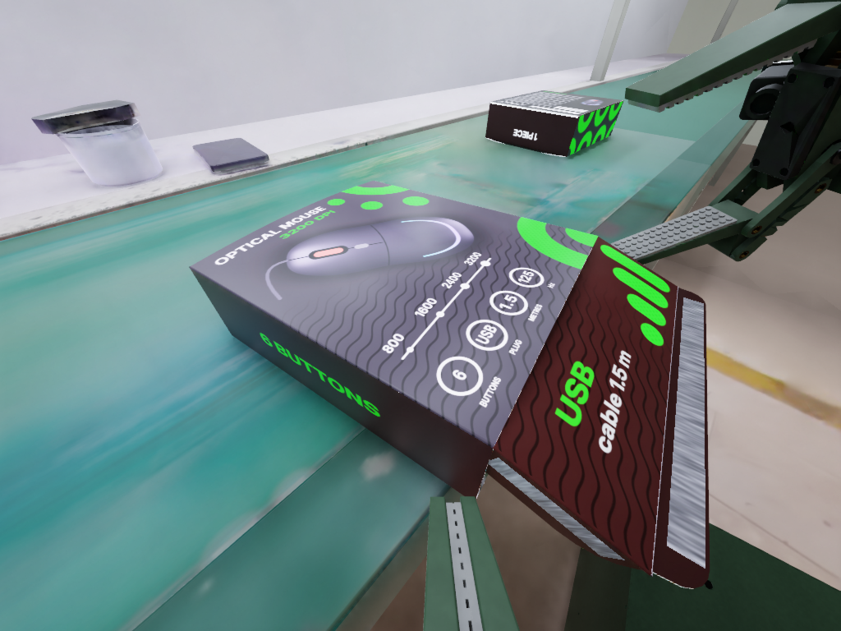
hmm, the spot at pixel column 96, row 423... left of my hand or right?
left
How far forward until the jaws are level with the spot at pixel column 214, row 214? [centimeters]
26.9
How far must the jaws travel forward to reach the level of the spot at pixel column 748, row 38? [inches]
2.6
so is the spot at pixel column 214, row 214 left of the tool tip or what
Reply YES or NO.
YES.
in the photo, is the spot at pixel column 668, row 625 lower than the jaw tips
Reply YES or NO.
YES.
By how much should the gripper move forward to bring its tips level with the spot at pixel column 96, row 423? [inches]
2.7
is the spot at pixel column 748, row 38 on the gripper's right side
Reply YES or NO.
YES.
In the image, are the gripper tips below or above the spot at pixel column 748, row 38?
Below.
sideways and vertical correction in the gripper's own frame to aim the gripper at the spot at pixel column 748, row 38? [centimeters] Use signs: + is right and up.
[13.3, 18.2]
